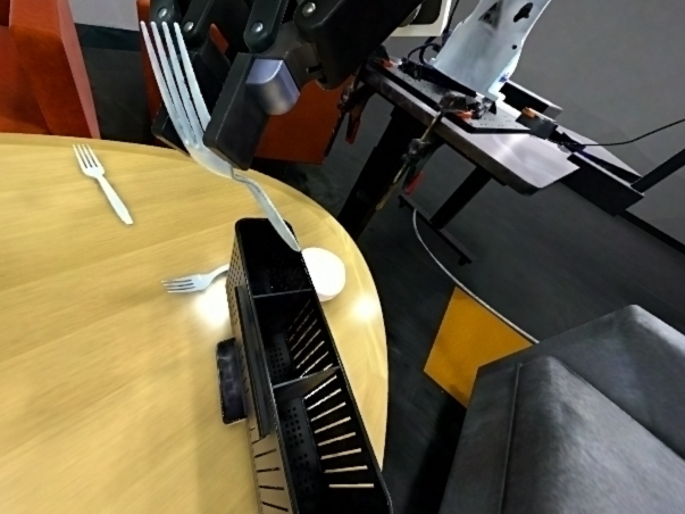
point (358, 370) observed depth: 33.2 centimeters
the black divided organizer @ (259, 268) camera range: 33.4 centimeters
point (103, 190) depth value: 31.9 centimeters
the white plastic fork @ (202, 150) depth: 9.8 centimeters
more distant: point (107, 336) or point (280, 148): point (280, 148)
